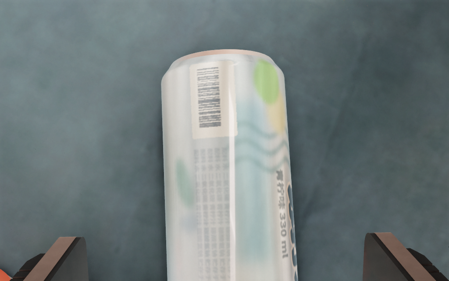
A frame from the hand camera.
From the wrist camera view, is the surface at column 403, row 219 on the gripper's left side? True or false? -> false
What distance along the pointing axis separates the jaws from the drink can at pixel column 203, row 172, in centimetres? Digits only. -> 4.1
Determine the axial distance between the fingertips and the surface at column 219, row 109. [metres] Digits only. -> 0.047
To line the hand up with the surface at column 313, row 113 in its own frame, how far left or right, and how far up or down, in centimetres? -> 4.8 to the right; 3.1 up
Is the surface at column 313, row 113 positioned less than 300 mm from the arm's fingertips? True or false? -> true
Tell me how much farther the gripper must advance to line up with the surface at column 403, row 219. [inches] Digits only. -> 3.6
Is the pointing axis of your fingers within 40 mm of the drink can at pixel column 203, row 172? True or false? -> true
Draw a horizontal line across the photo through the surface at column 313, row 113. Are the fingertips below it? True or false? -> true
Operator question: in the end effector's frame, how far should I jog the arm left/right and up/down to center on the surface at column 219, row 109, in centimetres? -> 0.2 to the left; 4.1 up
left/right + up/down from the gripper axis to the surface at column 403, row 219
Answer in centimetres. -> 9.3 to the right; 2.2 down
